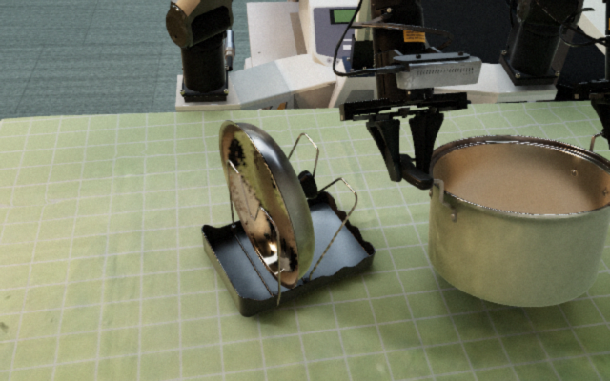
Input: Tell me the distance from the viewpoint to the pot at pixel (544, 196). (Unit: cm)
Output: 82.8 cm
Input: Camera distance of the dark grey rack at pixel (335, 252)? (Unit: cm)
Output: 83.3 cm
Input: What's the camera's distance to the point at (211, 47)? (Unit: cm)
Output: 99.6 cm
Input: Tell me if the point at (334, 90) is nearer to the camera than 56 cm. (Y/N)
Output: N
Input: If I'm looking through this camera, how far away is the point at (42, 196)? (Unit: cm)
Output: 90.0 cm
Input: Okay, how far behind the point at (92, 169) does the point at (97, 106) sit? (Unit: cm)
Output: 138.0 cm
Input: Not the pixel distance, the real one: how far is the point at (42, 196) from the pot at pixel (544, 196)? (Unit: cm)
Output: 71.2 cm
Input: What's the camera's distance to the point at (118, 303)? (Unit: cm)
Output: 76.6 cm
